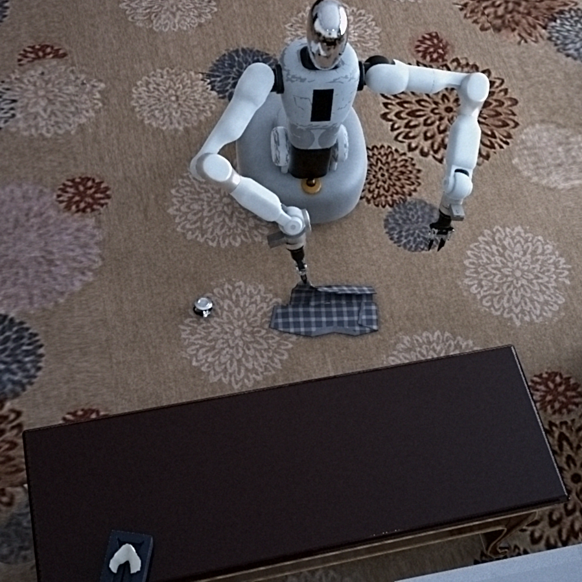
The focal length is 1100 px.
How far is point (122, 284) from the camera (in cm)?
409.5
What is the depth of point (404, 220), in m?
4.39
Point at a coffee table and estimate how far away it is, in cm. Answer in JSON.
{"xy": [312, 479], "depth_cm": 326.7}
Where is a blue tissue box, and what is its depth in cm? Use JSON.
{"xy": [126, 561], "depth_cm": 307.9}
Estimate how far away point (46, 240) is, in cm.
416.7
